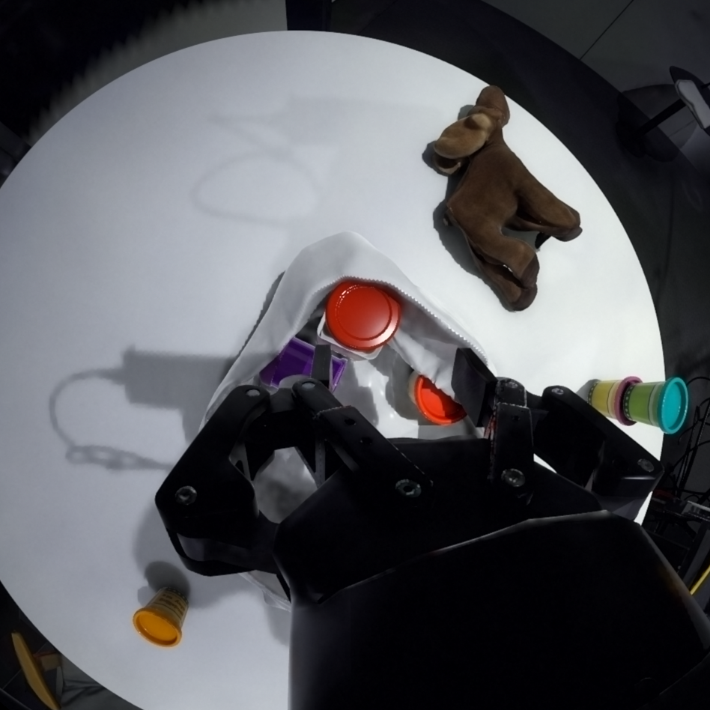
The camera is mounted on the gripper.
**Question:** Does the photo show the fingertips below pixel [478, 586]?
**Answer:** No.

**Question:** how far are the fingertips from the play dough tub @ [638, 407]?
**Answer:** Approximately 260 millimetres.

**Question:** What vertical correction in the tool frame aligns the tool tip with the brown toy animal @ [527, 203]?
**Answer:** Jog 81 millimetres up.

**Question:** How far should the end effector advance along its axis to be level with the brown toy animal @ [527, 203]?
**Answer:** Something like 132 millimetres.

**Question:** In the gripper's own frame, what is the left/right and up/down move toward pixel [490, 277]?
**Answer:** Needs 117 millimetres to the right and 9 millimetres up to point at pixel [490, 277].

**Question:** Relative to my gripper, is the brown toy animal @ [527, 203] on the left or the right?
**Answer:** I'd say right.

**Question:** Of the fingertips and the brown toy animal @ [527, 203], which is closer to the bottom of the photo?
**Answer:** The fingertips are nearer the bottom of the photo than the brown toy animal @ [527, 203].

